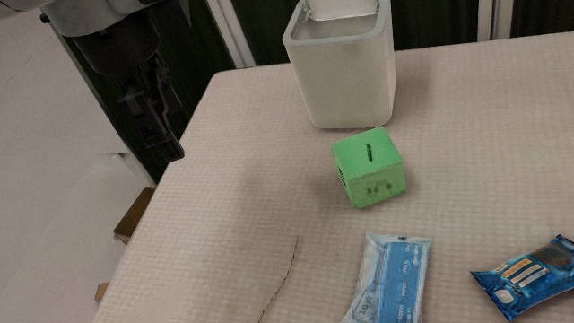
Need the camera-distance difference: the green cube seen at (x=363, y=167) minus the blue snack pack seen at (x=532, y=280). Reply in plain English. -> From the camera, the green cube seen at (x=363, y=167) is more distant than the blue snack pack seen at (x=532, y=280) by 10.9 centimeters.
Check whether the distance from the camera to the white trash bin seen at (x=343, y=33) is below 100 centimeters. True or false? -> True
The blue snack pack seen at (x=532, y=280) and the green cube seen at (x=363, y=167): distance? Reply in plain English. -> Between the blue snack pack seen at (x=532, y=280) and the green cube seen at (x=363, y=167), the distance is 21.5 centimeters.
How far away does pixel (x=418, y=313) sit from the point where this was shot? Reply in plain English. -> Pixel (x=418, y=313) appears at a camera distance of 45.6 centimeters.
Quick one: depth of pixel (x=143, y=70)? Reply in plain English. -> The camera sees pixel (x=143, y=70) at a depth of 44.5 centimeters.
Need depth of pixel (x=143, y=13) from the camera. Reply in plain English. -> Pixel (x=143, y=13) lies at roughly 41.7 centimeters from the camera.
